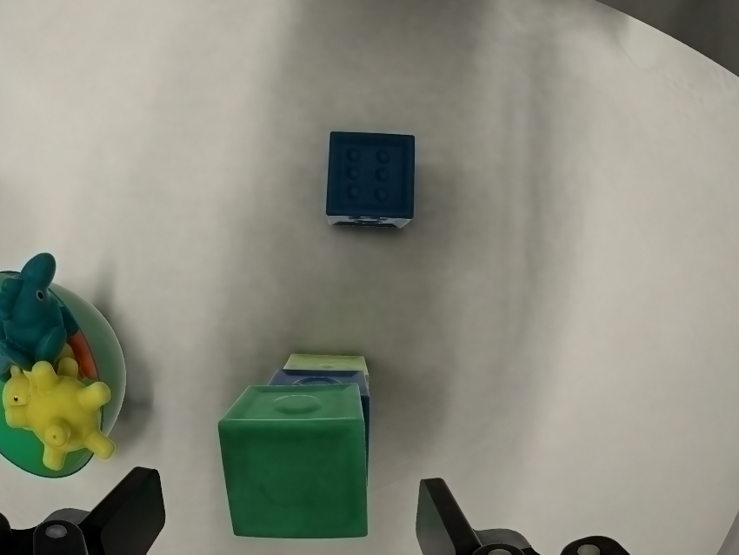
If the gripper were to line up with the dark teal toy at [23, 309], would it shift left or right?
Should be left.
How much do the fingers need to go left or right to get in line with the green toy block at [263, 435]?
Just about 11 mm to the left.
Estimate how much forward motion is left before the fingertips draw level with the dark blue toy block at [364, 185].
About 132 mm, forward only.
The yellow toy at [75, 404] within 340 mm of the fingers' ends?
Yep
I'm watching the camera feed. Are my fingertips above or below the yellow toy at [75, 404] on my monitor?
The fingertips appear below the yellow toy at [75, 404] in the picture.
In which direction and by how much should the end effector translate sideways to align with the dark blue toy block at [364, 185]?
Just about 36 mm to the right.
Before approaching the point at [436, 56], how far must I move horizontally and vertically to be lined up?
The offset is 104 mm to the right and 237 mm up.
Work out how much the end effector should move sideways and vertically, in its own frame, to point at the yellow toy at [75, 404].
To center the yellow toy at [75, 404] on the tool axis, the gripper moves 134 mm to the left and 16 mm down.
